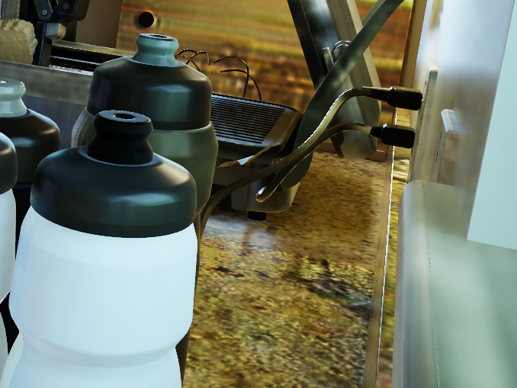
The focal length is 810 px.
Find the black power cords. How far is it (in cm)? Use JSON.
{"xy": [400, 95], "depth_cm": 74.0}
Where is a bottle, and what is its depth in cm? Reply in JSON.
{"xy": [71, 294], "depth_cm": 29.6}
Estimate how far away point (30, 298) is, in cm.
30.5
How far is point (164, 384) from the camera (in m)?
0.320
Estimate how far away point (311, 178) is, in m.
1.149
